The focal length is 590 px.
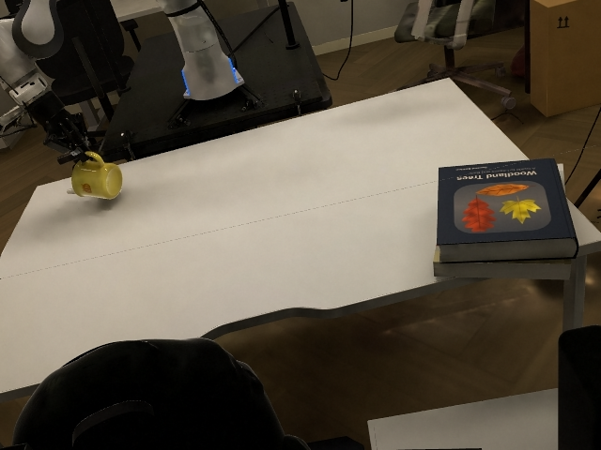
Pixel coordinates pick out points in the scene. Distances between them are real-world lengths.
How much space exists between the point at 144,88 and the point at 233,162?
0.726 meters

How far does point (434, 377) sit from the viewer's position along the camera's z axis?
1.708m

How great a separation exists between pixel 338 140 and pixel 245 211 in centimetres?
33.4

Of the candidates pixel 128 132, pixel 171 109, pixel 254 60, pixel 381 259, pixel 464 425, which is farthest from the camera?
pixel 254 60

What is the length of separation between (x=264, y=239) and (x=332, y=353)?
797mm

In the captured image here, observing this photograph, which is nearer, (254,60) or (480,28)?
(254,60)

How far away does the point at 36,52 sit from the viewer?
4.038 feet

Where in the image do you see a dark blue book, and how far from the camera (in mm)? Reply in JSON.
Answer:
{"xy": [507, 223], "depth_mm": 935}

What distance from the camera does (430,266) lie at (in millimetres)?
1010

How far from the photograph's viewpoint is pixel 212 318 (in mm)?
1030

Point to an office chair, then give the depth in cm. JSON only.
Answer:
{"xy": [437, 18], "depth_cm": 280.0}

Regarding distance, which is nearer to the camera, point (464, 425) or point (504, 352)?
point (464, 425)

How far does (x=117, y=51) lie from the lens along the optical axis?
308.5cm

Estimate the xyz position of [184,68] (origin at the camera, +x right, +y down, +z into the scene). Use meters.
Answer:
(-0.338, -0.455, 1.712)

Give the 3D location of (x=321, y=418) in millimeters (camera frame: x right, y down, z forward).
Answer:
(60, 554, 1681)

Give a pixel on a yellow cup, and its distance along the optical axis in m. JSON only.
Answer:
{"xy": [108, 179], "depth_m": 1.428}

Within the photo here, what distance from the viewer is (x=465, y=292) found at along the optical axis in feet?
6.410

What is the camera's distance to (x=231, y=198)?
1359 millimetres

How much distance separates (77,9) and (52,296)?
215.8 centimetres

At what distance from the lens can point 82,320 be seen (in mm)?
1111

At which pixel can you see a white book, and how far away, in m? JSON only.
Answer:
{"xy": [545, 272], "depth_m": 0.916}
